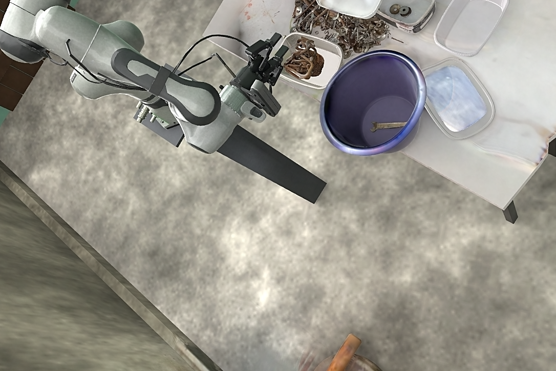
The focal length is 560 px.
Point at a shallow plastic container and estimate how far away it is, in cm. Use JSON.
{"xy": [457, 95], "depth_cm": 153.5}
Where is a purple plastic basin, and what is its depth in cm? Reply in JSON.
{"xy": [389, 86], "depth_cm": 158.8}
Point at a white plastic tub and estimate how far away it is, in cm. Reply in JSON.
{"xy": [424, 1], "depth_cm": 163.6}
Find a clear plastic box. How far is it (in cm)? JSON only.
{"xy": [467, 38], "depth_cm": 155.9}
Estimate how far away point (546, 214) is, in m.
2.514
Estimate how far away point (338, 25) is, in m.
1.732
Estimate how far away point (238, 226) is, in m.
3.159
